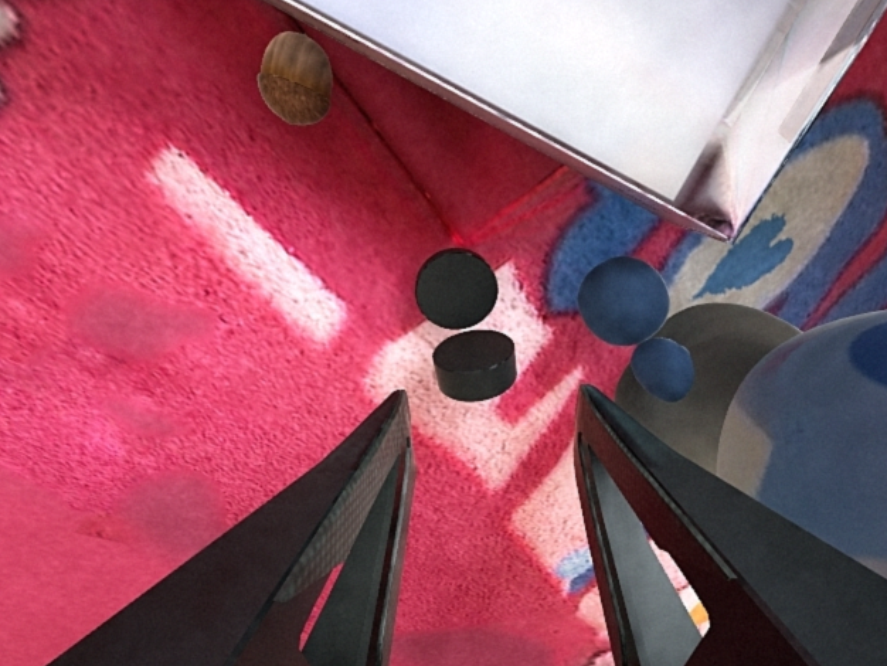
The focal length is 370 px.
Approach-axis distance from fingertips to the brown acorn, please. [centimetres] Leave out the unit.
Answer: 4.2
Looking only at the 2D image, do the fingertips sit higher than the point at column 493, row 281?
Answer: no
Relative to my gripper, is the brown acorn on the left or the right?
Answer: left
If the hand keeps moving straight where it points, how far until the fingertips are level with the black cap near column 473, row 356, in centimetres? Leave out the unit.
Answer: 3.5
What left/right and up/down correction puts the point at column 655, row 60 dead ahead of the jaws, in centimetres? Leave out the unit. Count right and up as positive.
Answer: [+5.9, +8.4]
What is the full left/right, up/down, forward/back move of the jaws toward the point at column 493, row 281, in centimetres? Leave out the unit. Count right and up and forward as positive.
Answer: [+0.3, +1.2, +5.3]
